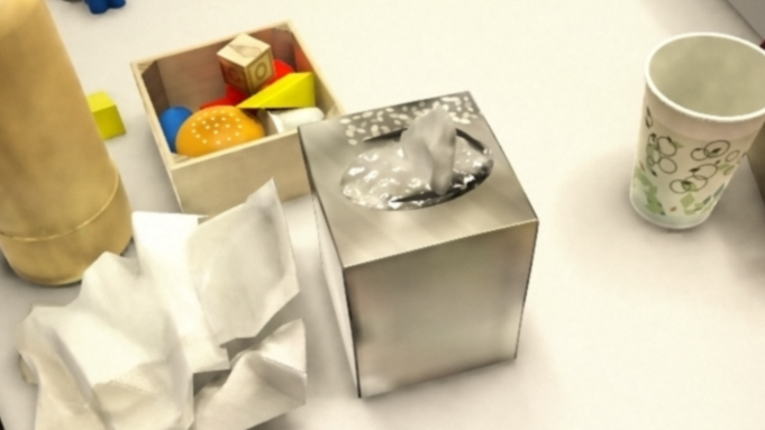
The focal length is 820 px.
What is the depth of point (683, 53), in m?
0.56
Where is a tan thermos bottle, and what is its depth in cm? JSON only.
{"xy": [7, 147], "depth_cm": 48.0}
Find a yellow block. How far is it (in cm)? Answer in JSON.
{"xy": [282, 93], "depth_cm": 60.9}
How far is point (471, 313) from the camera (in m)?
0.47
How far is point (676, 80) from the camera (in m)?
0.57
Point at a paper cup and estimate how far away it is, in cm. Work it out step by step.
Location: (689, 118)
Endpoints: (633, 206), (739, 38)
Apparent span = √((739 − 633)² + (206 − 38)²) = 199 px
True span ≈ 13.1 cm
Distance = focal length × true span / apparent span = 820 × 13.1 / 199 = 54.0 cm
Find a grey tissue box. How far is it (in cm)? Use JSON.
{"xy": [463, 245], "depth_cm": 42.5}
